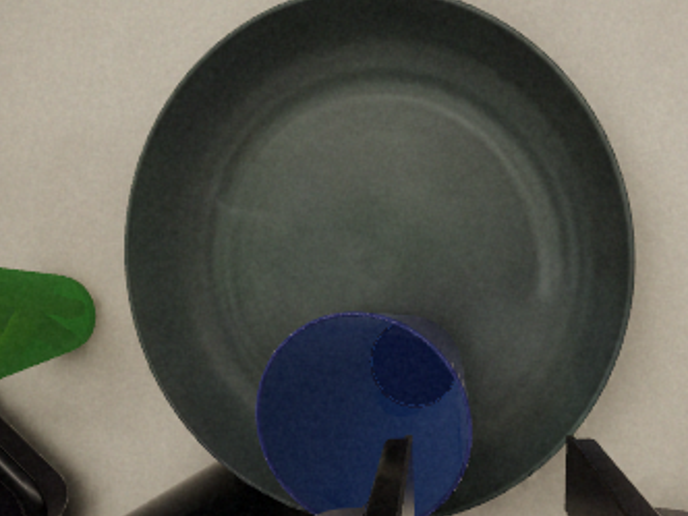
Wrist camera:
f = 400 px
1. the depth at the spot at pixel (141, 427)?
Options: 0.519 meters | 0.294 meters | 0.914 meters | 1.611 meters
0.294 meters
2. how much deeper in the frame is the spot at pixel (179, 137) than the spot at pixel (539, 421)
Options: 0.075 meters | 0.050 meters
0.075 meters
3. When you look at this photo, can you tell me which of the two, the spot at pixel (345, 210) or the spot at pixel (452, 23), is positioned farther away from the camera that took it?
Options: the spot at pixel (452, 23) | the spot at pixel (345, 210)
the spot at pixel (345, 210)
